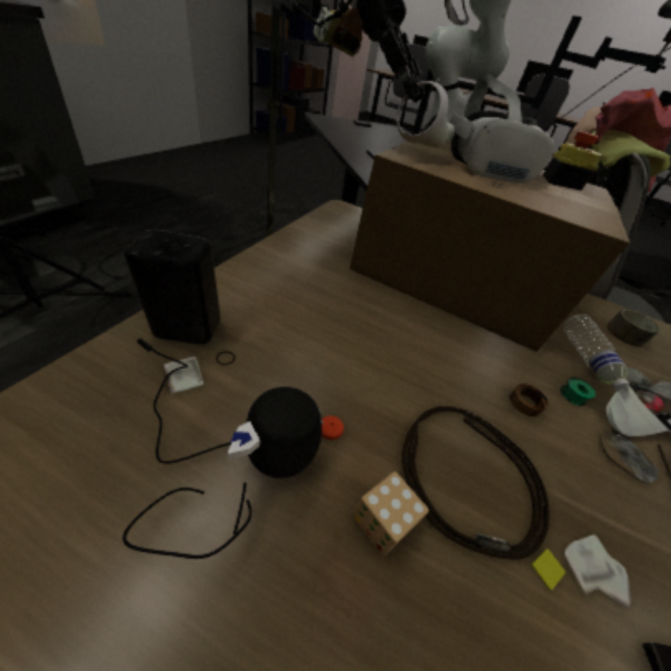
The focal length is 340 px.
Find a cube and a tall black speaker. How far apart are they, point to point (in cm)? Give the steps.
Cube: pixel (382, 501), depth ≈ 38.1 cm
Tall black speaker: pixel (189, 283), depth ≈ 47.7 cm
Offset across the image ≈ 37.4 cm
Depth offset = 47.7 - 38.1 = 9.6 cm
Straight-line distance = sqrt(offset across the image^2 + depth offset^2) = sqrt(37.4^2 + 9.6^2) = 38.6 cm
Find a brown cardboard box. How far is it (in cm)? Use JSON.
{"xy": [410, 240], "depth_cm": 71.6}
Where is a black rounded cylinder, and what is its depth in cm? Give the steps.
Location: (285, 423)
Edges: (262, 472), (298, 388)
Size in pixels = sqrt((298 - 262)^2 + (472 - 388)^2) = 91 px
Real size ≈ 10.7 cm
Distance = focal length * real size / size in pixels = 340 * 10.7 / 91 = 40.0 cm
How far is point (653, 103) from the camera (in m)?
0.752
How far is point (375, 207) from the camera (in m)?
0.709
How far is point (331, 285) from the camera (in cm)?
76.8
